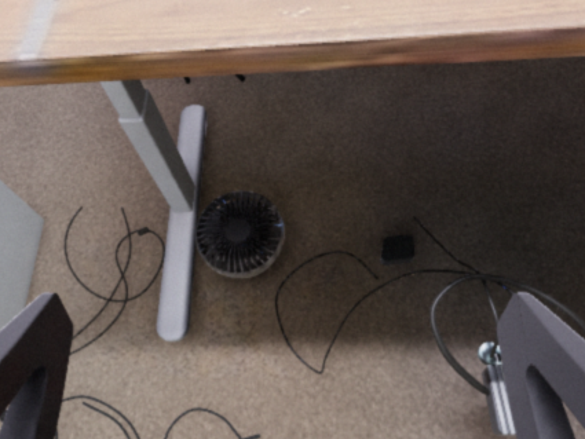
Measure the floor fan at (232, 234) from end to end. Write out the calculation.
True size ≈ 21.3 cm
Opposite edges: (195, 234), (284, 234)
Size in the image = 284 − 195 = 89 px
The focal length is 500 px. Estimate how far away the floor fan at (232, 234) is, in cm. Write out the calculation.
Distance from the camera = focal length × true size / size in the image = 500 × 21.3 / 89 = 119.7 cm
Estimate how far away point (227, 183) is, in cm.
131.5
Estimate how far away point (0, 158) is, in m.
1.442
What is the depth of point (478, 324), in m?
1.074
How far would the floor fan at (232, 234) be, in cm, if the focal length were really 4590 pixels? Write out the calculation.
Distance from the camera = focal length × true size / size in the image = 4590 × 21.3 / 89 = 1098.5 cm
